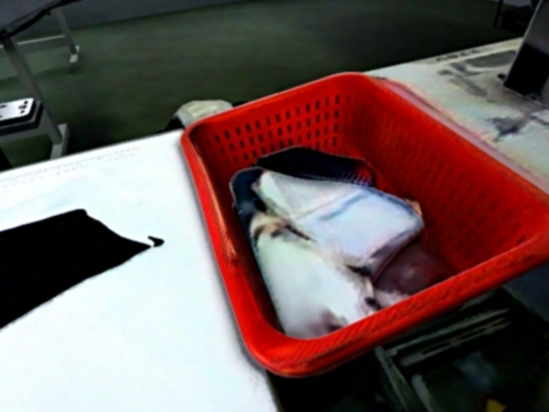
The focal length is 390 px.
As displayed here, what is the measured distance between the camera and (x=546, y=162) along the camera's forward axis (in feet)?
1.317

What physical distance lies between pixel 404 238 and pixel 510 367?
84.7 centimetres

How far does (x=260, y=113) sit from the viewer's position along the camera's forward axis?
571 millimetres

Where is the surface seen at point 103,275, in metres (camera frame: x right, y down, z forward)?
(-0.158, 0.064, 0.366)

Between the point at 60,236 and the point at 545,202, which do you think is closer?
the point at 545,202

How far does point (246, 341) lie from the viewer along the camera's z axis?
29.1 cm

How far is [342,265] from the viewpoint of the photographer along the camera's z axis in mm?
418

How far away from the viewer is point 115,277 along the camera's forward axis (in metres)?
0.363

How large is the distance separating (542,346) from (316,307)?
1023 millimetres

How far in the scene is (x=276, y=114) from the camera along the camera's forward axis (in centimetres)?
57.8

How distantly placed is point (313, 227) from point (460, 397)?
812 millimetres

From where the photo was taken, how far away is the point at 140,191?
1.516 ft

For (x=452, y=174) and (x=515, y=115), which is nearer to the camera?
(x=452, y=174)

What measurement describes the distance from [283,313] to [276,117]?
1.013ft

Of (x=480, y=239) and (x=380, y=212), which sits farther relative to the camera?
(x=380, y=212)

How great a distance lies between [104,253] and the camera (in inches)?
15.19

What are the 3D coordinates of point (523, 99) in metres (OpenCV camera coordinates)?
(0.340, -0.146, 0.512)

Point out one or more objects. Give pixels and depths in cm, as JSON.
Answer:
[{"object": "red basket", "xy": [461, 207], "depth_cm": 41.7}]
